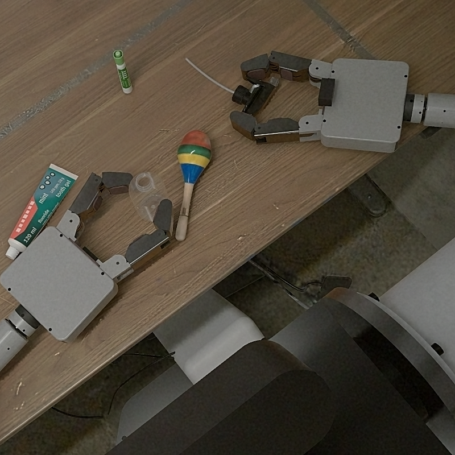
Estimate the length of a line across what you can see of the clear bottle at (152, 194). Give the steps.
Actual size: about 6.0 cm
Edges: (133, 203), (166, 188)
Apparent size = sqrt((166 - 133)^2 + (203 - 188)^2) = 36 px
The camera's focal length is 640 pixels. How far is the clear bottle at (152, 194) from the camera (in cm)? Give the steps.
Distance = focal length * actual size / apparent size = 640 * 6.0 / 36 = 106.7 cm
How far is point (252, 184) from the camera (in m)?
1.127
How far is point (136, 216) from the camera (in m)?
1.131
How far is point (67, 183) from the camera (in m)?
1.158
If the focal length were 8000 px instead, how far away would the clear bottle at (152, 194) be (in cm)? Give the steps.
Distance = focal length * actual size / apparent size = 8000 * 6.0 / 36 = 1333.3 cm
